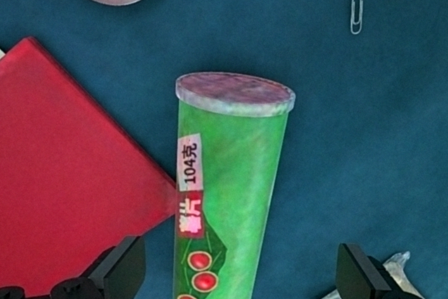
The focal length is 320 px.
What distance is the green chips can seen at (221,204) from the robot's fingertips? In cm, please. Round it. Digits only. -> 5
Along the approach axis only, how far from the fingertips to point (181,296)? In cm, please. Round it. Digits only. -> 8
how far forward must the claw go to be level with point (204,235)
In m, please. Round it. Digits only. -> 0.06
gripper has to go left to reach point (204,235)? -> yep
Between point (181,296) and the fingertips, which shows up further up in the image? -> the fingertips
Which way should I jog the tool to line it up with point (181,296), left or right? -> left
